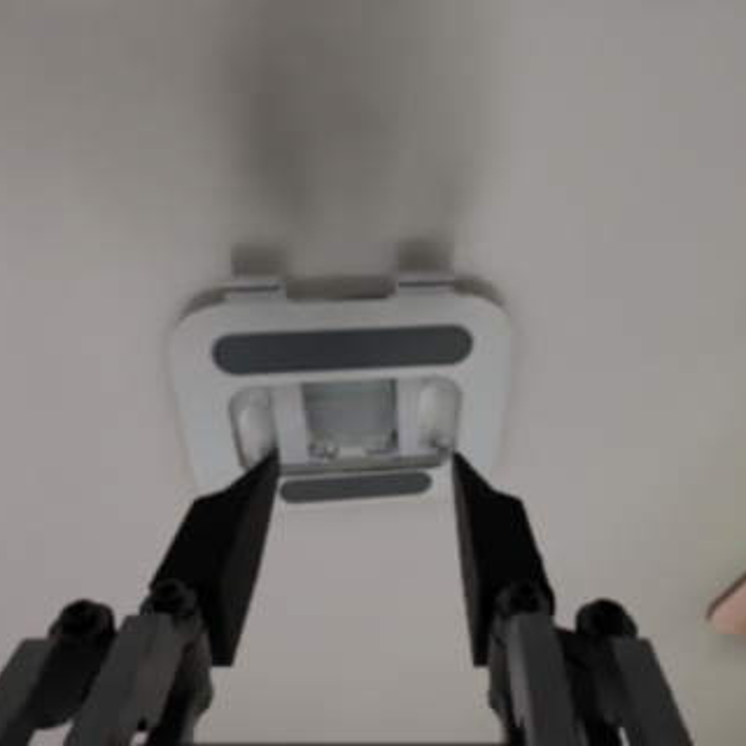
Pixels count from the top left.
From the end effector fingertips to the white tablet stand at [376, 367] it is 100mm.
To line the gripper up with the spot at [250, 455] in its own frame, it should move 67mm left and 62mm down.
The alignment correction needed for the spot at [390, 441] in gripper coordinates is 5mm right and 55mm down.
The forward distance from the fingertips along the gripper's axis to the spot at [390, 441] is 118mm.
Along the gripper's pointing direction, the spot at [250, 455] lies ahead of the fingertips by 115mm.
